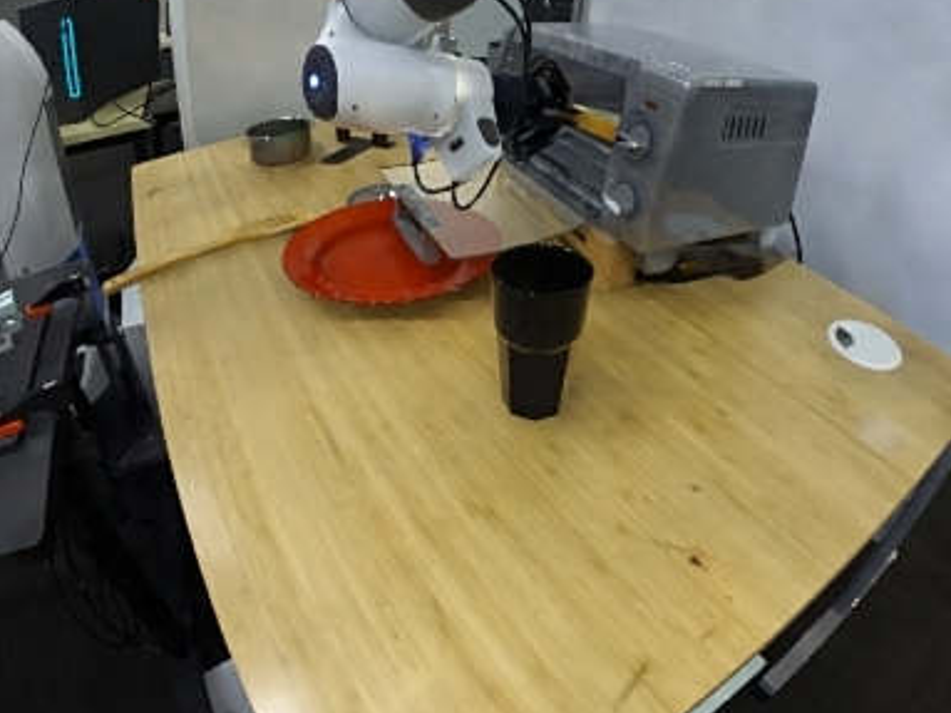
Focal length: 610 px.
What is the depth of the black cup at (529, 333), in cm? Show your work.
Physical span ≈ 14.1 cm
Endpoints: (513, 414), (547, 243)
Span in the image = √((547 - 513)² + (414 - 243)²) = 174 px
Distance = focal length · physical span / span in the image = 610 · 14.1 / 174 = 49.4 cm
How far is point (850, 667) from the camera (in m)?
1.07
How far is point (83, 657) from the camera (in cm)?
90.6
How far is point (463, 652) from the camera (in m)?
0.33
